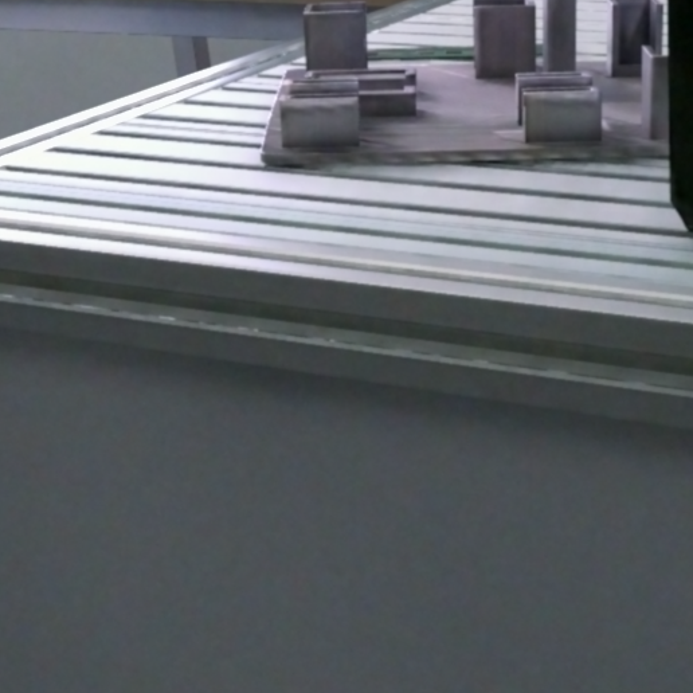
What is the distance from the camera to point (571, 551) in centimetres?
67.3

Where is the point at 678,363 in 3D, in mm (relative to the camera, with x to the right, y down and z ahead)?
(115, 6, 623)

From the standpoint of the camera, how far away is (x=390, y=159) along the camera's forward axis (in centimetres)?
82.4

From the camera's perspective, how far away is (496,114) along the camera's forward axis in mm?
891

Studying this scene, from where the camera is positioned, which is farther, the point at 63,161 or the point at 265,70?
the point at 265,70

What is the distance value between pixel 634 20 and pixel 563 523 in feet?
1.333

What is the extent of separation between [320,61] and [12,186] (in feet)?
0.749

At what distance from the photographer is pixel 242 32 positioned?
6.527ft

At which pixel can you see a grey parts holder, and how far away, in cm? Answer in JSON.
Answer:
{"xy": [591, 118], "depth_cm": 82.7}

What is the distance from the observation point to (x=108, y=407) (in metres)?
0.752

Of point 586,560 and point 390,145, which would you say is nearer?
point 586,560

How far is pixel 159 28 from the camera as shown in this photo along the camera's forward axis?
2.041 metres

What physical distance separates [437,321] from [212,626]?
0.195 metres

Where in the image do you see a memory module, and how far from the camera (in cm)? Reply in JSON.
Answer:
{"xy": [402, 53], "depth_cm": 108.8}

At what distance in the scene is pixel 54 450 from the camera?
0.774m

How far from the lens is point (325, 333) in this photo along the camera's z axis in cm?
68.3

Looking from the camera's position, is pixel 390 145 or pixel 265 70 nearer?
pixel 390 145

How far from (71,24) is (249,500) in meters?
1.462

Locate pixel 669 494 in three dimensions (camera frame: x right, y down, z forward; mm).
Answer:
(116, 53, 647)
